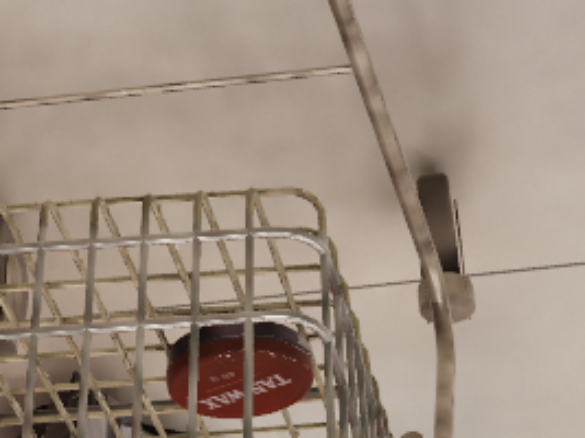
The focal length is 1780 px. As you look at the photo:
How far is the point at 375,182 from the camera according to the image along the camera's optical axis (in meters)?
1.51

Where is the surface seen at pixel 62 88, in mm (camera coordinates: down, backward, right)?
(-102, -1392, -180)

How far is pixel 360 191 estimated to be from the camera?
1515 mm

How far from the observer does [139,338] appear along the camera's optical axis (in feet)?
2.15

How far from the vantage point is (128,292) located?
63.96 inches

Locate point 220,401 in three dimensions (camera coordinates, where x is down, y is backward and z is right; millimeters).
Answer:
(83, -812, -33)

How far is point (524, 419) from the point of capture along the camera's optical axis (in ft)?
6.01

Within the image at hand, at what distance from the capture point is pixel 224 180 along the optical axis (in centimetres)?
149.5

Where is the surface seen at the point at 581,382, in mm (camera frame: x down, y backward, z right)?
(157, -1776, 278)

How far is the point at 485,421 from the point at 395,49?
0.58 m

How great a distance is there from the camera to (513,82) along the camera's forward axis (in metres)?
1.41

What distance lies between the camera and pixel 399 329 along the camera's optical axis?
1.69 meters

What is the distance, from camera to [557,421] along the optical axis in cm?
183.6

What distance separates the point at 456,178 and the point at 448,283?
4.95 inches
